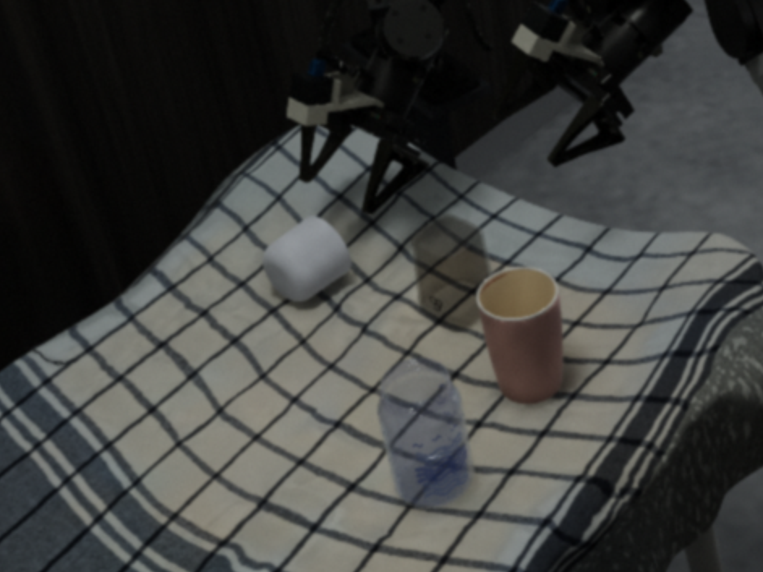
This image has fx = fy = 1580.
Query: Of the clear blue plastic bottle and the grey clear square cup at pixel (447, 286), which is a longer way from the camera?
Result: grey clear square cup
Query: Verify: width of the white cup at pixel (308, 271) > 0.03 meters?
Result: yep
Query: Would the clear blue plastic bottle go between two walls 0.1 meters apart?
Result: yep
